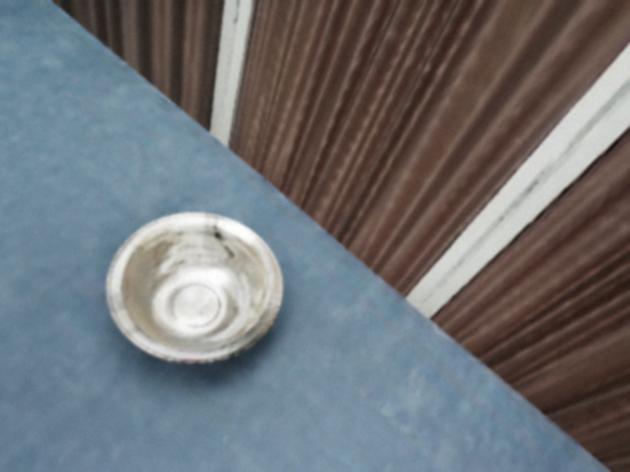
the bowl at pixel (192, 279) camera distance: 17.2in
measured depth of the point at (580, 164): 23.4in
the point at (315, 283) distance from lens: 18.4in
the point at (315, 283) to the bowl at pixel (192, 279) dist: 4.5in
farther of the point at (545, 323) and the point at (78, 428): The point at (545, 323)
the point at (220, 146) to the point at (123, 424) depth separation: 7.0in
the point at (444, 275) depth estimate: 33.6in
distance the point at (545, 323) to the point at (220, 146): 23.3in
